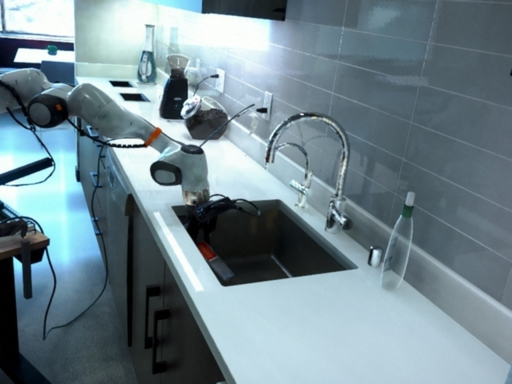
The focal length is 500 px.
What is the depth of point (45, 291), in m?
2.638
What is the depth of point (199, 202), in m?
1.572
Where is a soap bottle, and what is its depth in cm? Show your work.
Location: (392, 283)
Edge pixels: (389, 290), (411, 192)
Span in the image = √((411 - 389)² + (290 - 192)²) = 100 px
Actual span ≈ 26.8 cm
Depth = focal length × actual span / span in the image = 500 × 26.8 / 100 = 134.0 cm
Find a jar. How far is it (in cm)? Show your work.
Location: (193, 105)
Edge pixels: (182, 115), (199, 97)
Span in the image = √((199 - 182)² + (115 - 97)²) = 25 px
Actual span ≈ 12.6 cm
Depth = focal length × actual span / span in the image = 500 × 12.6 / 25 = 252.0 cm
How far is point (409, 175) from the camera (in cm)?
136.1
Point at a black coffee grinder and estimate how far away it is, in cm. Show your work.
Location: (175, 98)
Edge pixels: (171, 119), (180, 58)
Span in the image = √((180 - 171)² + (119 - 58)²) = 62 px
Actual span ≈ 33.8 cm
Depth = focal length × actual span / span in the image = 500 × 33.8 / 62 = 272.6 cm
